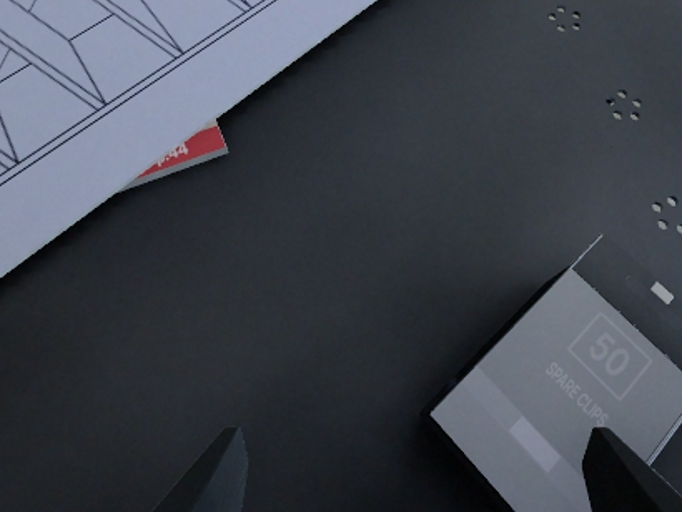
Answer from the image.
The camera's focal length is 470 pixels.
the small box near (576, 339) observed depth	0.144 m
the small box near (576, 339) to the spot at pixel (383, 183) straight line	0.091 m
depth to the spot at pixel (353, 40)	0.211 m
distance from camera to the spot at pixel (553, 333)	0.145 m
